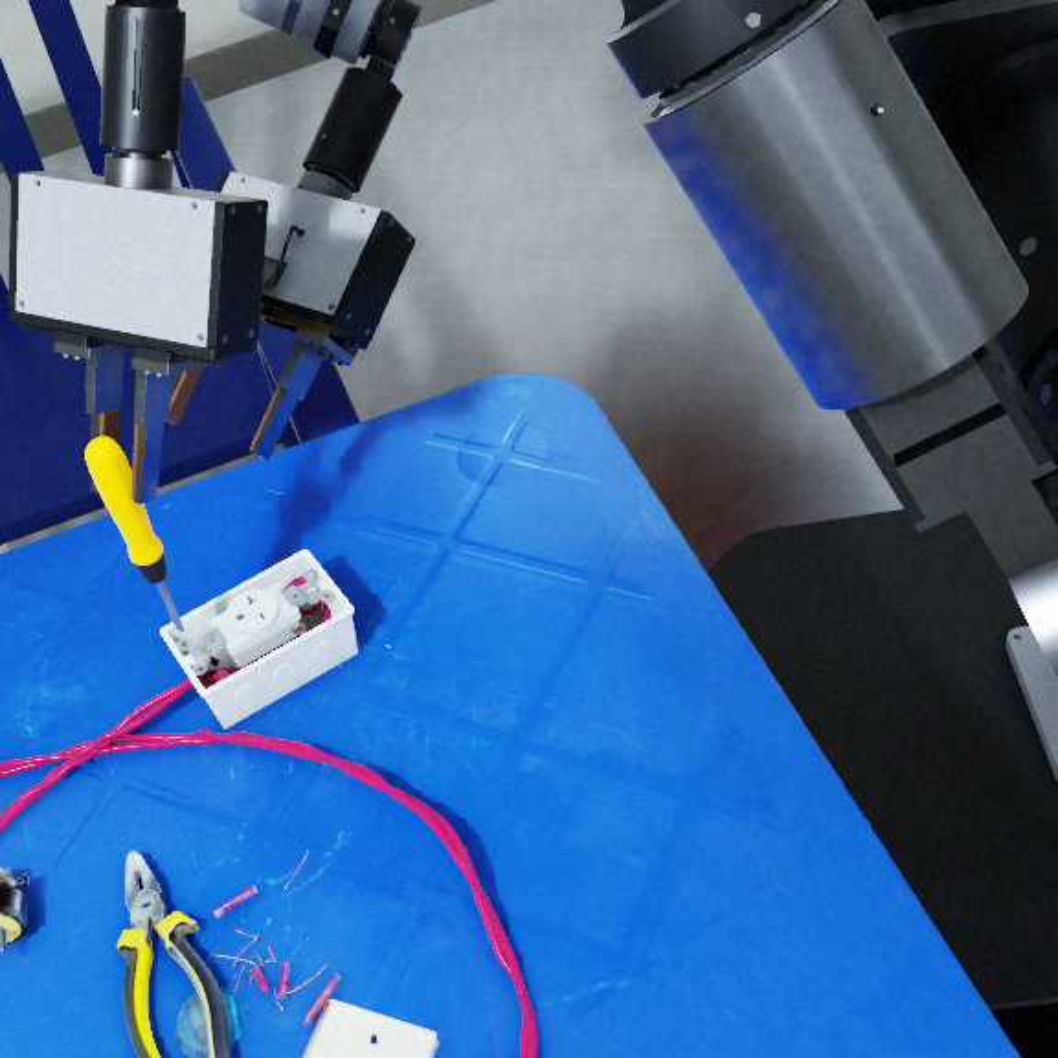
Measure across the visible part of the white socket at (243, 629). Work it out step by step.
Real span: about 9.4 cm
Endpoints: (193, 656), (321, 588)
Span in the image = sqrt((321 - 193)^2 + (656 - 588)^2) = 145 px
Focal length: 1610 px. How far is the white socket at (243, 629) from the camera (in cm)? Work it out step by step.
Depth = focal length * real span / span in the image = 1610 * 9.4 / 145 = 104.4 cm
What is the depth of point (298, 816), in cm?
98.5
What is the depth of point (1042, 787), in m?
1.37
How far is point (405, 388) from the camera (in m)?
2.36
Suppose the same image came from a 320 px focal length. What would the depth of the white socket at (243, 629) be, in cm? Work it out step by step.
Depth = focal length * real span / span in the image = 320 * 9.4 / 145 = 20.7 cm
